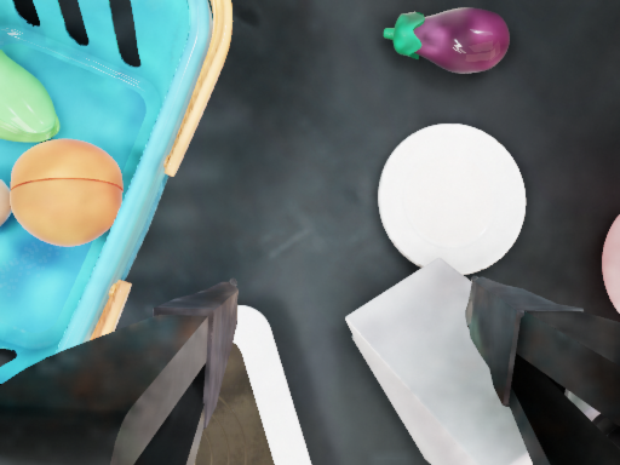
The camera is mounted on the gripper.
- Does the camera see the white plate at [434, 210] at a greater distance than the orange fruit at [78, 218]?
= Yes
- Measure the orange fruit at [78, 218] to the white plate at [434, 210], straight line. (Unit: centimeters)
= 22.0
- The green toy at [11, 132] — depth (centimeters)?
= 35.8
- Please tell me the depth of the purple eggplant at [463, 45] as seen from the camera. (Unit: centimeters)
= 37.0
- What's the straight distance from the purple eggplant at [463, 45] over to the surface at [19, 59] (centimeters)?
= 27.3
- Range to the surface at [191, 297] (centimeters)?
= 13.2
